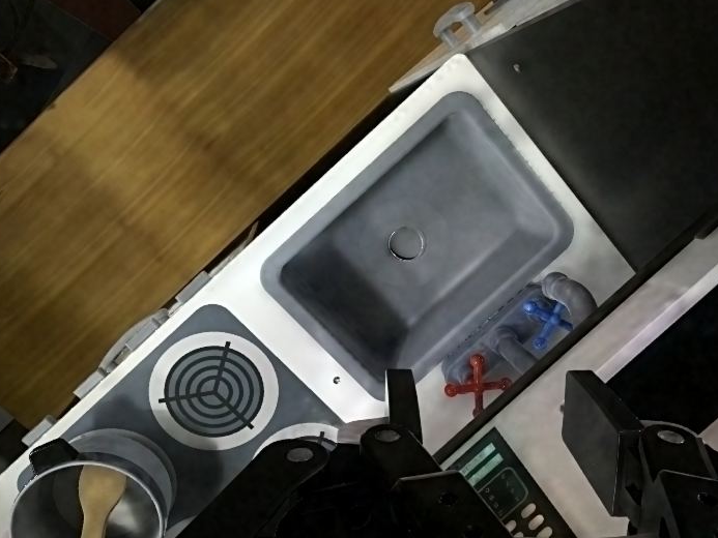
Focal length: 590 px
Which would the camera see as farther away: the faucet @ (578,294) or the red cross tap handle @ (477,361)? the red cross tap handle
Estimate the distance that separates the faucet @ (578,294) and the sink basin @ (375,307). 25.1 centimetres
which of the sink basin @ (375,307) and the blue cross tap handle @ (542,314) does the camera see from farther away the sink basin
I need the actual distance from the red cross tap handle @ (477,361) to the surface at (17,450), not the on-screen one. 104.1 centimetres
